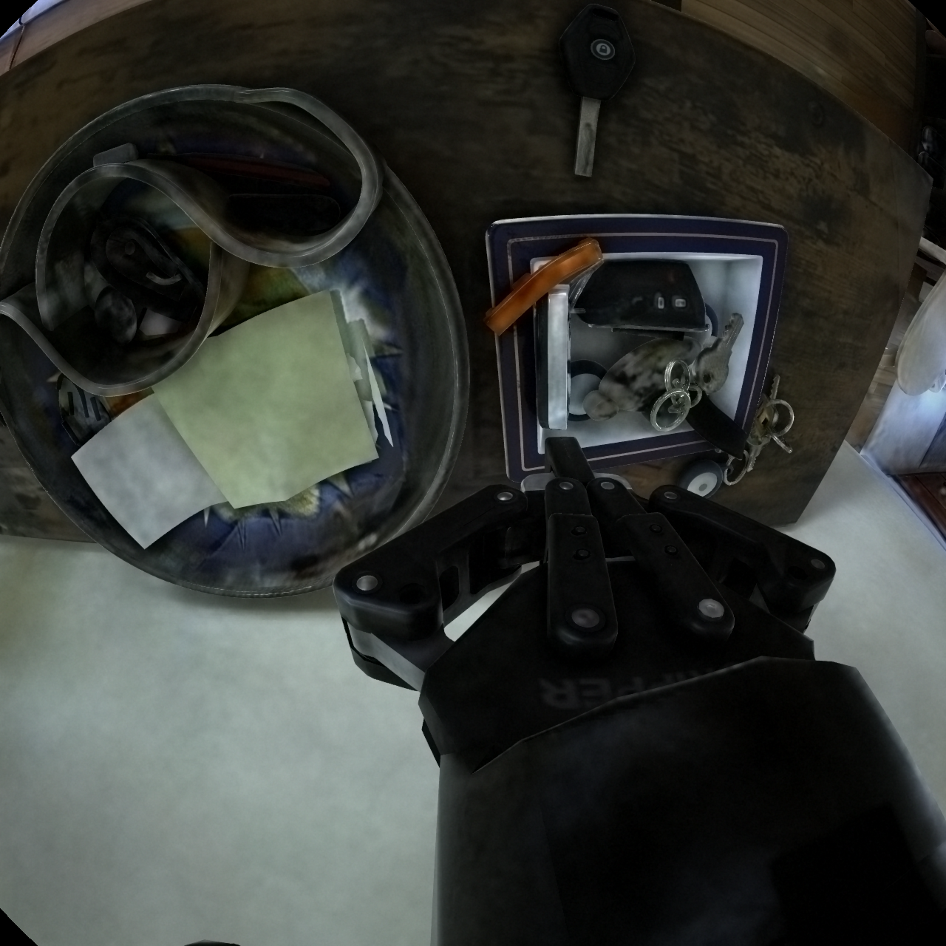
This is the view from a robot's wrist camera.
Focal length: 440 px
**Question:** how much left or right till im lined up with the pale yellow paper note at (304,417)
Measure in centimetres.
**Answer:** The left/right gap between the gripper fingers and the pale yellow paper note at (304,417) measures 12.1 cm left.

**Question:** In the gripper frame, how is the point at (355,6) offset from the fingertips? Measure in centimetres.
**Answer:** The hand-frame displacement from the fingertips to the point at (355,6) is 8.5 cm left, 20.2 cm up and 3.3 cm forward.

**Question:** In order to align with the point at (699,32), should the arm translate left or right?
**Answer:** To center on the point at (699,32), the arm must translate right.

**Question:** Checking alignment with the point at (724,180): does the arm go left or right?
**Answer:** Aligning the TCP with the point at (724,180) requires a shift to the right.

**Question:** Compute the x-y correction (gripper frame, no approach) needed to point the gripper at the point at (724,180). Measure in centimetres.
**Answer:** To line the gripper up with the point at (724,180) in its own frame, it should move 9.9 cm right and 13.3 cm up.

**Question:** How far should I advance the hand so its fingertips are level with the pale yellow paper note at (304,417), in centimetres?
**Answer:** Along the gripper's pointing direction, the pale yellow paper note at (304,417) lies ahead of the fingertips by 4.9 cm.

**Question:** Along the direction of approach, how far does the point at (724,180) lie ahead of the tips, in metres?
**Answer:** Projected onto the approach axis, the distance from the fingertips to the point at (724,180) comes to 0.071 m.

